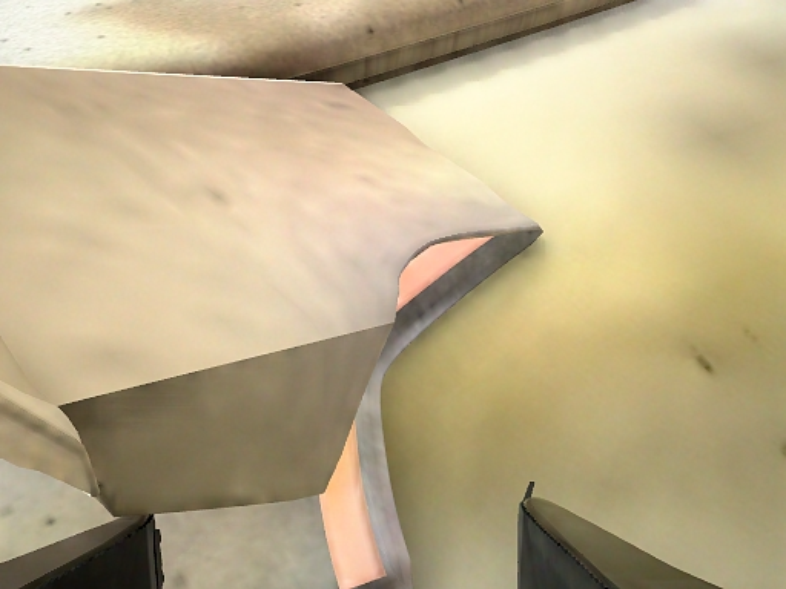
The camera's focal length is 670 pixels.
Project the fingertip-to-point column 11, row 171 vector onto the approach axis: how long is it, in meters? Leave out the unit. 0.043
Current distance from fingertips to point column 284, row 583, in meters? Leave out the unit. 0.044
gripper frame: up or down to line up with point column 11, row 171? up
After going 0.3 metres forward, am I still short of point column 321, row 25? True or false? false
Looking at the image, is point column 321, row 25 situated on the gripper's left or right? left
